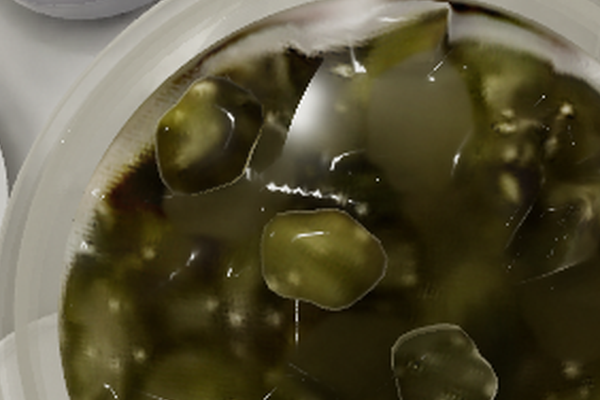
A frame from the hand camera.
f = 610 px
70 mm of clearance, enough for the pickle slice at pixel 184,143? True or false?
true
